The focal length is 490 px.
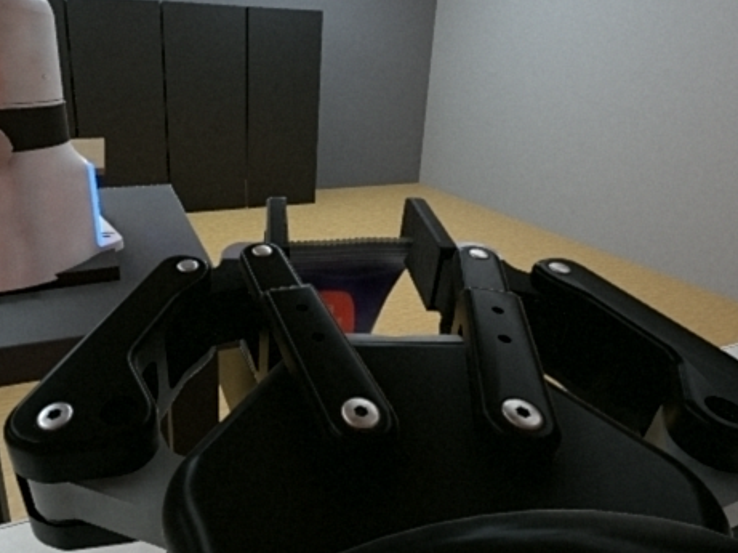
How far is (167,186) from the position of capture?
68.6 centimetres

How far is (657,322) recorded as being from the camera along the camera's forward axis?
4.73 inches

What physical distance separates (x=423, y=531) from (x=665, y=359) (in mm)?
82

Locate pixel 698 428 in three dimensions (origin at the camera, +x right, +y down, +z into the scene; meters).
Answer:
(0.051, 0.023, 0.099)

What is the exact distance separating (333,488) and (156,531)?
2.9cm

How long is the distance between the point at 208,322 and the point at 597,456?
3.20 inches

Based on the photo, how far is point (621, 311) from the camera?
0.12 m

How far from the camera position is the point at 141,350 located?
9.1 centimetres

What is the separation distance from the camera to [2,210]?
12.46 inches

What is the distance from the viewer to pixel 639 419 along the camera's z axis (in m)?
0.12

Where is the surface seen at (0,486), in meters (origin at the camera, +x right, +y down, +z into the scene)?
(-0.596, 0.324, 0.715)

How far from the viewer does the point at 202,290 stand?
0.11 meters

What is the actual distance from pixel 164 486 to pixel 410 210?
0.11 m

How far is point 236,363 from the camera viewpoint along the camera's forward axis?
42.5 cm

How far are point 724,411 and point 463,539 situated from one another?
0.08 m

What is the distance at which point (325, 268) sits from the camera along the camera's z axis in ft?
0.56

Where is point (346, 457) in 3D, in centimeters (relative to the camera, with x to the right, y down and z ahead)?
(-0.6, 2.5, 7.6)
